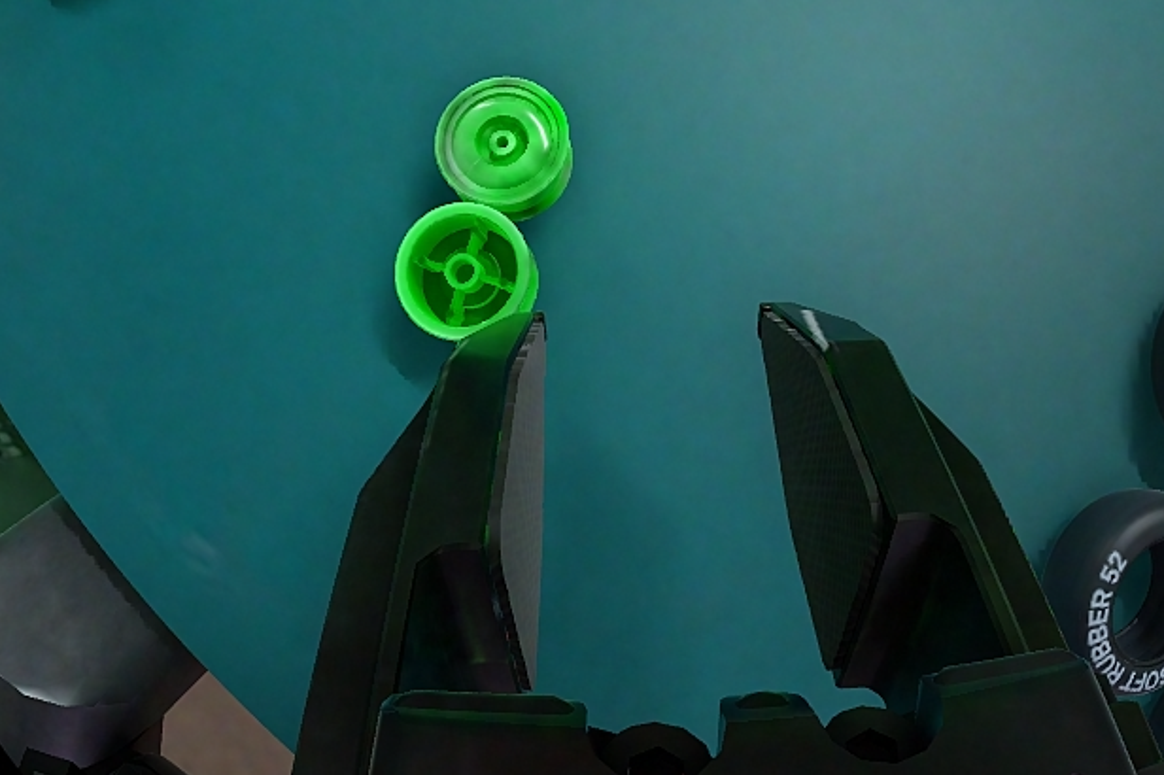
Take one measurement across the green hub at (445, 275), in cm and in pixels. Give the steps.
Physical size ≈ 2.6 cm
Endpoints: (398, 295), (525, 242)
Size in pixels = √((525 − 398)² + (295 − 242)²) = 138 px
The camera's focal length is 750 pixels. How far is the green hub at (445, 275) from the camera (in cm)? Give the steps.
Depth = focal length × physical size ÷ size in pixels = 750 × 2.6 ÷ 138 = 14.1 cm
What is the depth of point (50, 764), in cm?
3.2
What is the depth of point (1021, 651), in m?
0.046
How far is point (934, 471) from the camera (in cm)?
6.2
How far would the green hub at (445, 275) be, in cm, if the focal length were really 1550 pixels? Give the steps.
Depth = focal length × physical size ÷ size in pixels = 1550 × 2.6 ÷ 138 = 29.2 cm
